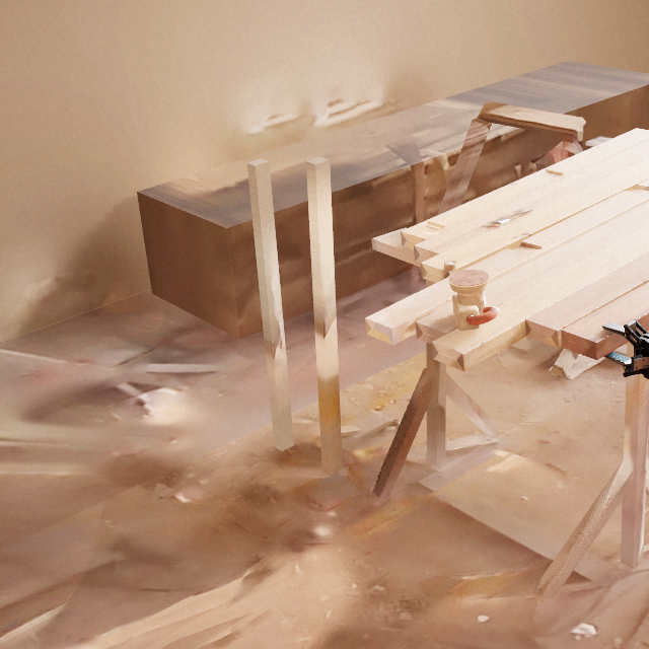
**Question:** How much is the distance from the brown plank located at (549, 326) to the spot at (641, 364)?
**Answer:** 0.24 m.

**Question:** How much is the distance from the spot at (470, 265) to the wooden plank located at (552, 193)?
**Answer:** 0.53 m.

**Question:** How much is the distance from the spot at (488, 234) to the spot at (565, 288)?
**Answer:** 0.42 m.

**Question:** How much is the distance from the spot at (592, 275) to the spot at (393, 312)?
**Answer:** 0.51 m.

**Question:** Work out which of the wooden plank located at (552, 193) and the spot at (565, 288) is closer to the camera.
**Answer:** The spot at (565, 288).

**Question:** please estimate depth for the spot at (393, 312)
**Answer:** 2.83 m.

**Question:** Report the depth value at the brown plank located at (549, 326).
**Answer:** 2.67 m.

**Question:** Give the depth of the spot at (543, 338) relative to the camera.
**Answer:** 2.69 m.

